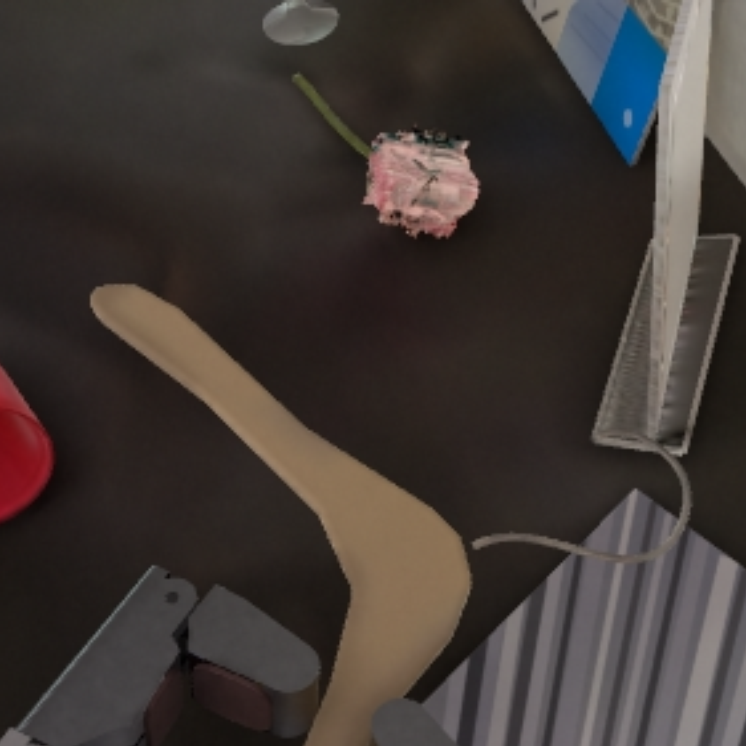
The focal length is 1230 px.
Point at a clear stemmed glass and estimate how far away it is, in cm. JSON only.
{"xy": [301, 30], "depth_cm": 85.7}
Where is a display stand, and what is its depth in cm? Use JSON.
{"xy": [641, 399], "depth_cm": 63.0}
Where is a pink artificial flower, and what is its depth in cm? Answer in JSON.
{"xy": [420, 189], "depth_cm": 68.6}
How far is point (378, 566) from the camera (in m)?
0.481
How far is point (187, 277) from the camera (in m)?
0.715
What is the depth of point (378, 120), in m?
0.797
